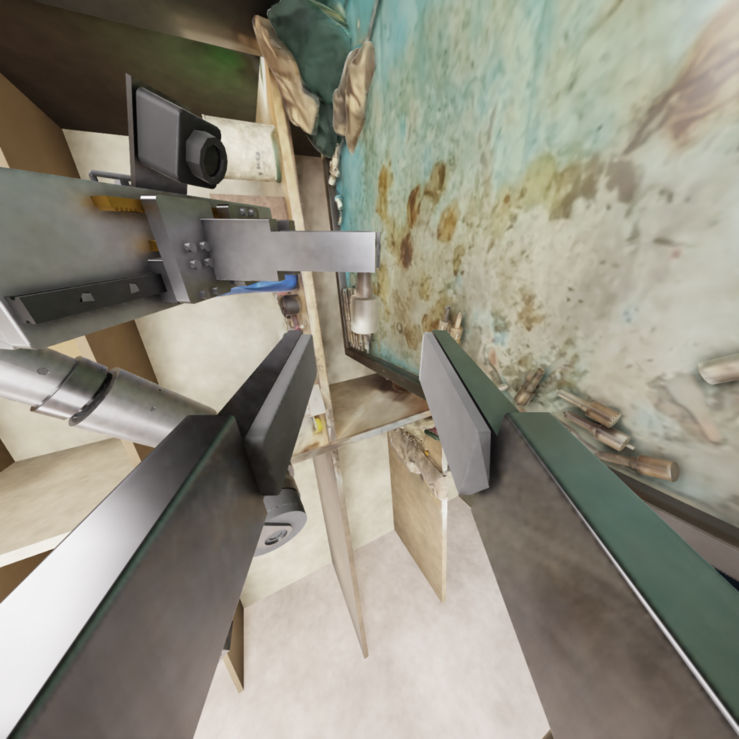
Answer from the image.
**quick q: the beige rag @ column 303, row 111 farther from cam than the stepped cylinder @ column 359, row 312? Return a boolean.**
true

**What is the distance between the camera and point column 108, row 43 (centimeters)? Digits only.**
46.2

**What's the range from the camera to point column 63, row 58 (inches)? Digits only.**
18.9

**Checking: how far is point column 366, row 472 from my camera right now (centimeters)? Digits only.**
140.6

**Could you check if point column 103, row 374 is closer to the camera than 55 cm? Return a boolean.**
true

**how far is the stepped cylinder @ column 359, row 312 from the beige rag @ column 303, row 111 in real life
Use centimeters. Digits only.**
59.9

